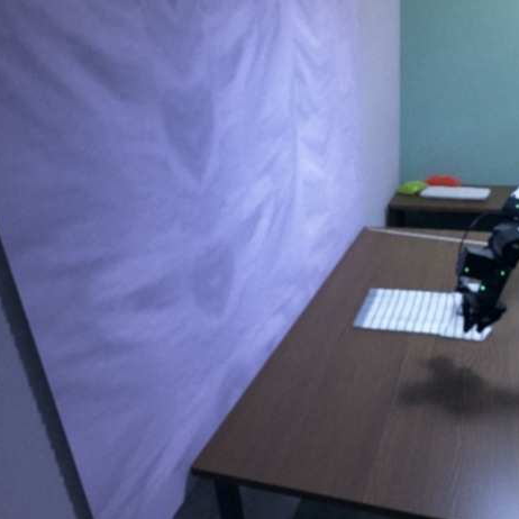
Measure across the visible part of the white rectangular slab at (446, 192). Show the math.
Physical size: about 38.4 cm
Endpoints: (422, 192), (488, 194)
Apparent size = sqrt((488 - 422)^2 + (194 - 192)^2) = 66 px
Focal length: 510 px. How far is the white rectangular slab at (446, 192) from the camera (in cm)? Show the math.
Depth = focal length * physical size / apparent size = 510 * 38.4 / 66 = 296.7 cm
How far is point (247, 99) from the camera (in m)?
1.234
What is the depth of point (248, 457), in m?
1.112
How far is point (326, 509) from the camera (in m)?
1.856
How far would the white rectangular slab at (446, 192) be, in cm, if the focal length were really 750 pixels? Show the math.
Depth = focal length * physical size / apparent size = 750 * 38.4 / 66 = 436.4 cm
